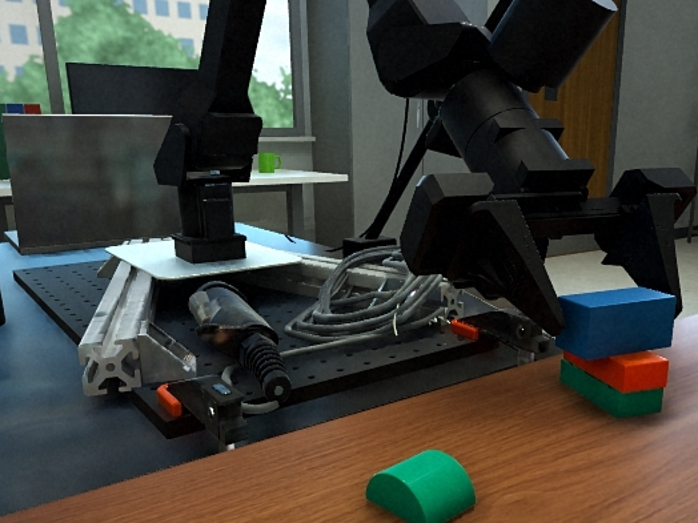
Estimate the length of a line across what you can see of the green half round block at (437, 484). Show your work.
True size: about 3.5 cm
Endpoints: (387, 510), (466, 471)
Apparent size = sqrt((466 - 387)^2 + (510 - 471)^2) = 88 px
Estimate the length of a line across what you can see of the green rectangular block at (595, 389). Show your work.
True size: about 6.4 cm
Endpoints: (559, 379), (661, 409)
Apparent size = sqrt((661 - 559)^2 + (409 - 379)^2) = 106 px
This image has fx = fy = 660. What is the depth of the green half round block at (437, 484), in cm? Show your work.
Distance = focal length * true size / apparent size = 660 * 3.5 / 88 = 26.2 cm
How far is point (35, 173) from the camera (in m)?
1.013
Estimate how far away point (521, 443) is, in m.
0.324
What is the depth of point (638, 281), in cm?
40.4
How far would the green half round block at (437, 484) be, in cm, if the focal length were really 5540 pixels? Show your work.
Distance = focal length * true size / apparent size = 5540 * 3.5 / 88 = 220.3 cm
